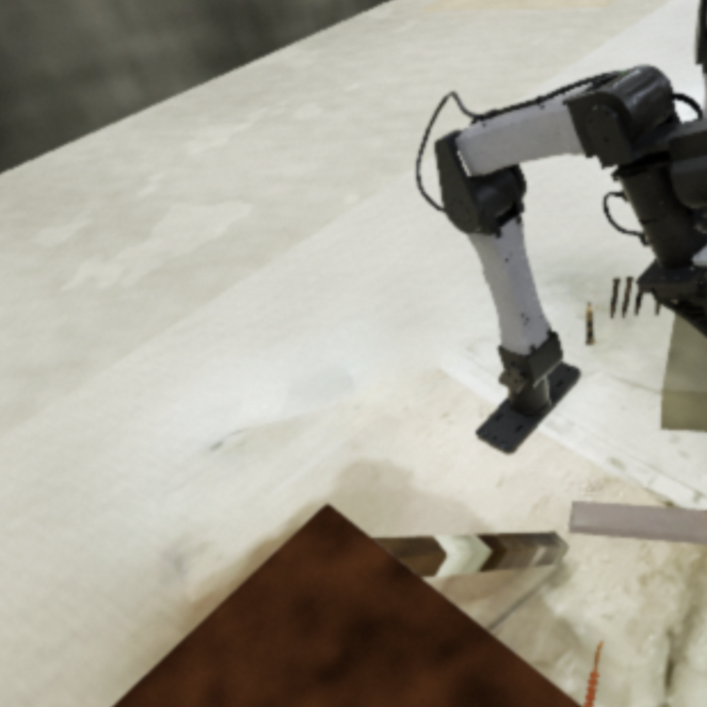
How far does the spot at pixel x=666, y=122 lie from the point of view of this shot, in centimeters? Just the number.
54.5

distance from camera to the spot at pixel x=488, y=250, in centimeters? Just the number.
78.8

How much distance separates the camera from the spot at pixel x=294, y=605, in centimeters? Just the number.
57.8

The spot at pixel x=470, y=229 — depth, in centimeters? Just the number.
76.4

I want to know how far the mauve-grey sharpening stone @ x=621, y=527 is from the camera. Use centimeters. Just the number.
78.6

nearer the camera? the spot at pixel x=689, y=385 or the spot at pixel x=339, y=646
spot at pixel x=339, y=646

